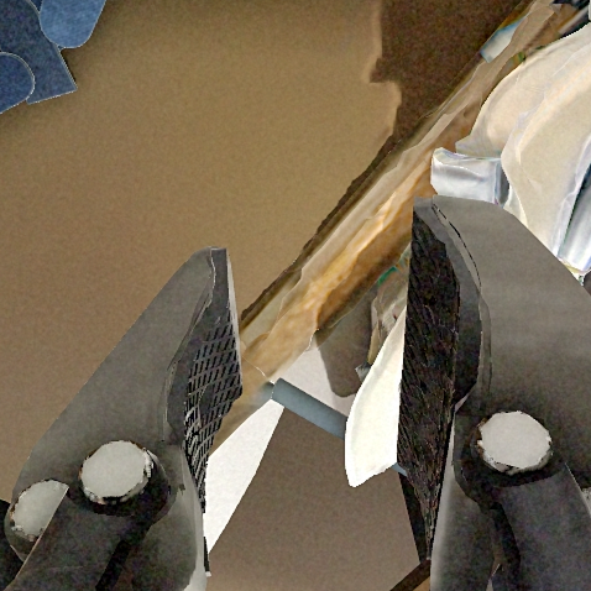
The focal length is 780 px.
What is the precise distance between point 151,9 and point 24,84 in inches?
2.07

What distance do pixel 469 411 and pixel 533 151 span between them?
14.3 centimetres

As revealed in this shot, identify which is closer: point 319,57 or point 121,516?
point 121,516

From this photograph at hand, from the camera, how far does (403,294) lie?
1.046 ft

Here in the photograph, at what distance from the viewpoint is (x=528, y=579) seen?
0.229ft

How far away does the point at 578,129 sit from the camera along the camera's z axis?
218 millimetres

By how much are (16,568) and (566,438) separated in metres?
0.065

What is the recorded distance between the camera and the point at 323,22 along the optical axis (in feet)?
0.923

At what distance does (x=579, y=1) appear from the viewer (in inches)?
9.90

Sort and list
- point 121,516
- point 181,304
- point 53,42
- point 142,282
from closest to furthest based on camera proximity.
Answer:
1. point 121,516
2. point 181,304
3. point 53,42
4. point 142,282

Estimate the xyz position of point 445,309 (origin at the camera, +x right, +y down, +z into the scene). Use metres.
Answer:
(0.019, 0.002, 0.097)

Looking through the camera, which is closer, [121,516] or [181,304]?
[121,516]

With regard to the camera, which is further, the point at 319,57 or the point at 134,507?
the point at 319,57

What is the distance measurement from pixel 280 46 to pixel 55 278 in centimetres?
13.2

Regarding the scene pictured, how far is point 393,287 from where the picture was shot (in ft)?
1.051

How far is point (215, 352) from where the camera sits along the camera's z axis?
0.372 ft

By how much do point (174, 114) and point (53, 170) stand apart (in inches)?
2.04

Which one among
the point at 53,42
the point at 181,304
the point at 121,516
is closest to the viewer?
the point at 121,516

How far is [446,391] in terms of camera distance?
0.100 meters

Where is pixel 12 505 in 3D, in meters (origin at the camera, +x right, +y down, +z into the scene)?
(-0.033, 0.025, 0.093)

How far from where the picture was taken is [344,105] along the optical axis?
0.297 metres

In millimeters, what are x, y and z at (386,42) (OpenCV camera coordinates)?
(33, -92, 286)

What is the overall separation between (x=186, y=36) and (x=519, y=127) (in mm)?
126
